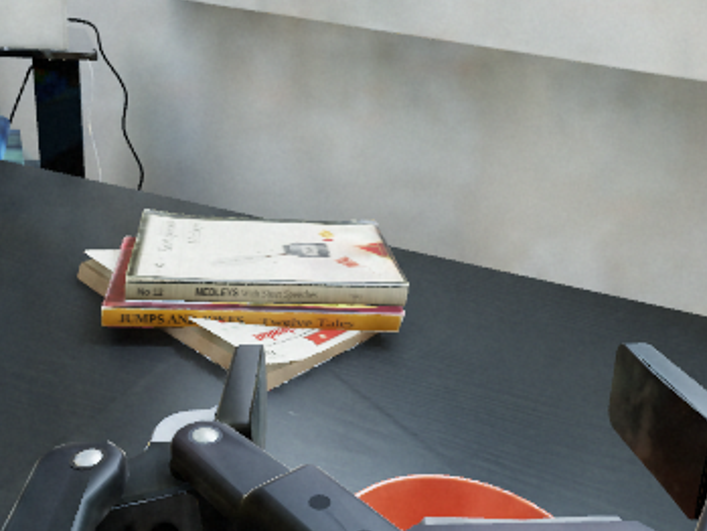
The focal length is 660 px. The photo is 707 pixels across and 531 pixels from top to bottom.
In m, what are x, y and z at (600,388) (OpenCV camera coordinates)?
(0.151, 0.075, 0.413)

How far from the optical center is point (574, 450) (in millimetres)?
352

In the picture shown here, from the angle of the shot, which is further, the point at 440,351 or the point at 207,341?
the point at 440,351

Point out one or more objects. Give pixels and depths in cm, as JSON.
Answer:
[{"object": "cream book", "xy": [223, 268], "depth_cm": 41.3}]

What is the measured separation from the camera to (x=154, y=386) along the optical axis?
1.171ft

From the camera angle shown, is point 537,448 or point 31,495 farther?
point 537,448

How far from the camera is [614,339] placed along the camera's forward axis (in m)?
0.475

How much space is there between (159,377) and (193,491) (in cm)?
27.3

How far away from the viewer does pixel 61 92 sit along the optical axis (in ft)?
3.604

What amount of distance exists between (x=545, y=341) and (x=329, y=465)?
207 millimetres

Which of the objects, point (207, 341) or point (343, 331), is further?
point (343, 331)

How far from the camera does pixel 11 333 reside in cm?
38.6

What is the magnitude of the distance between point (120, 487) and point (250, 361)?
0.045 m

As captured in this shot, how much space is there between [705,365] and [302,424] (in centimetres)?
28.5

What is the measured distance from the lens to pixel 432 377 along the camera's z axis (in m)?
0.400

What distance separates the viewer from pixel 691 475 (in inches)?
5.13

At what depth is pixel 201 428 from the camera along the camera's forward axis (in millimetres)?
111

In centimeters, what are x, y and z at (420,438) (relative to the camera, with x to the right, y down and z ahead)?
(3.4, 9.0, 34.5)
